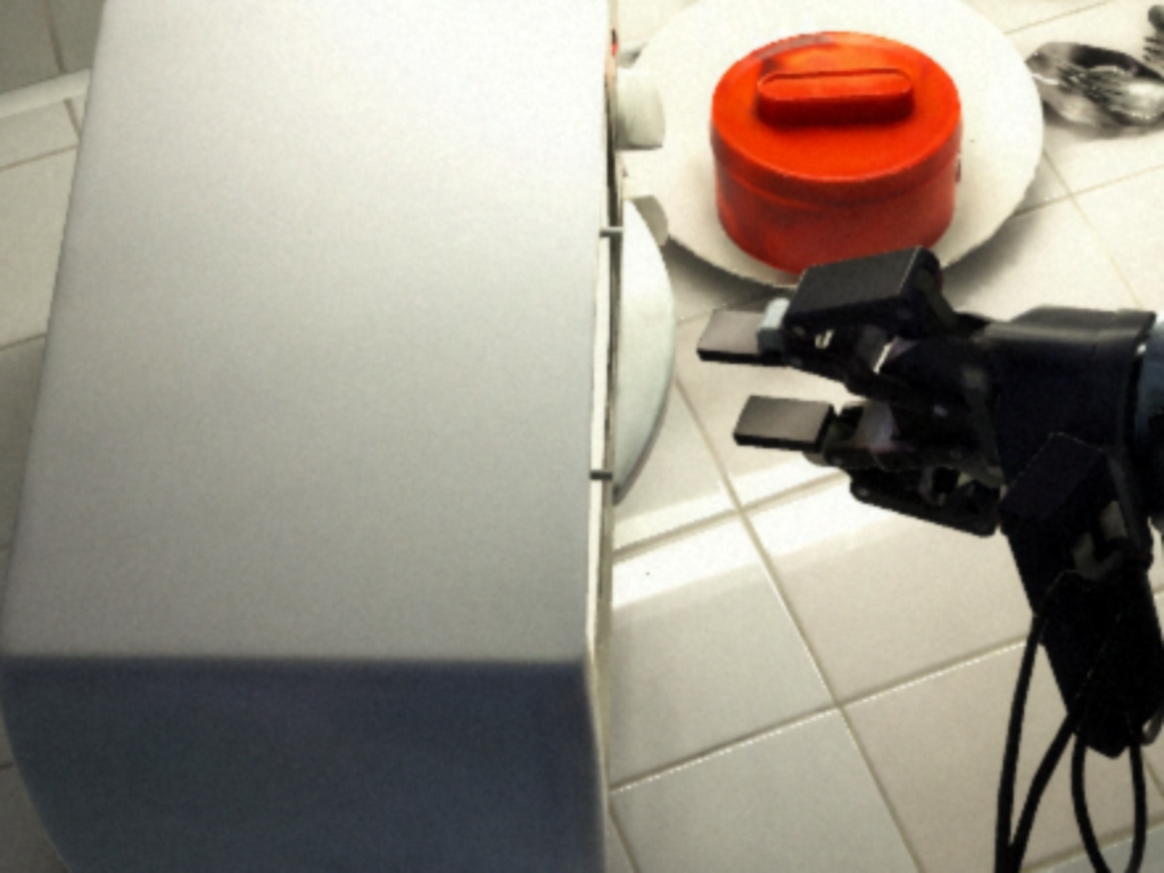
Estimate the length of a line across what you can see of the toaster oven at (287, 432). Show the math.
Physical size ≈ 24.5 cm
Opposite edges: (29, 432), (659, 432)
Apparent size = 659 - 29 = 630 px
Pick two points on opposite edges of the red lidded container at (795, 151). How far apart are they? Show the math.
Physical size ≈ 11.9 cm
Opposite edges: (712, 162), (962, 137)
Apparent size = √((962 - 712)² + (162 - 137)²) = 251 px
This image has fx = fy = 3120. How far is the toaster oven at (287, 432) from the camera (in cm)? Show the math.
Distance from the camera = focal length × physical size / apparent size = 3120 × 24.5 / 630 = 121.3 cm
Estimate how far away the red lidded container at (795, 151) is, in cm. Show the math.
Distance from the camera = focal length × physical size / apparent size = 3120 × 11.9 / 251 = 147.9 cm
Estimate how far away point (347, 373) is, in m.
1.23
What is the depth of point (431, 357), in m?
1.24
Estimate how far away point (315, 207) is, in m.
1.29
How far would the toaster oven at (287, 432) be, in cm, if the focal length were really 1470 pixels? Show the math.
Distance from the camera = focal length × physical size / apparent size = 1470 × 24.5 / 630 = 57.2 cm
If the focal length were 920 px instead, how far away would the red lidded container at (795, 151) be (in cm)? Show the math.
Distance from the camera = focal length × physical size / apparent size = 920 × 11.9 / 251 = 43.6 cm
